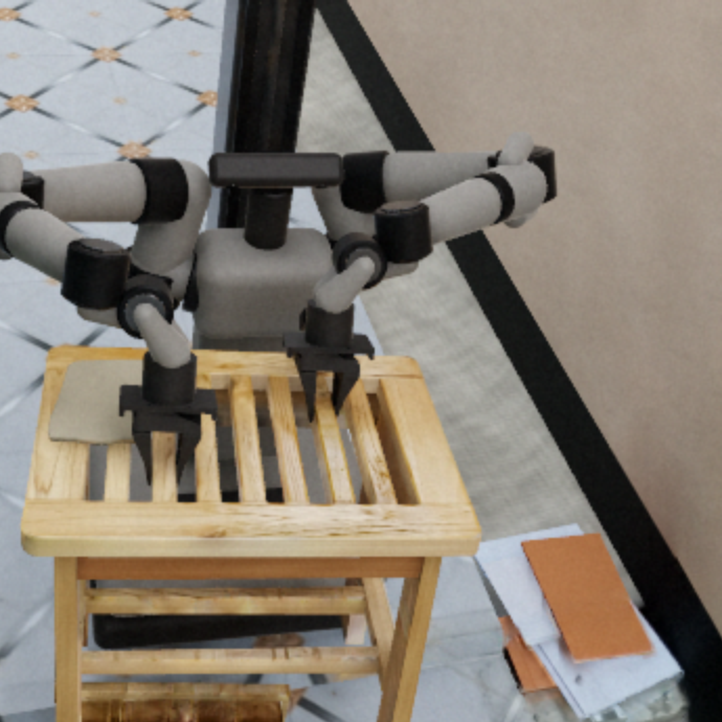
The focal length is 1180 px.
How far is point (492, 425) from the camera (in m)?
2.522
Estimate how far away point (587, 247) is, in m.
2.268
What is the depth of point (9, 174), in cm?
133.4
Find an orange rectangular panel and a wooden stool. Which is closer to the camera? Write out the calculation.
Orange rectangular panel: at (576, 587), depth ~ 212.9 cm
Wooden stool: at (346, 536), depth ~ 120.0 cm
Depths: 120.0 < 212.9
Closer: wooden stool
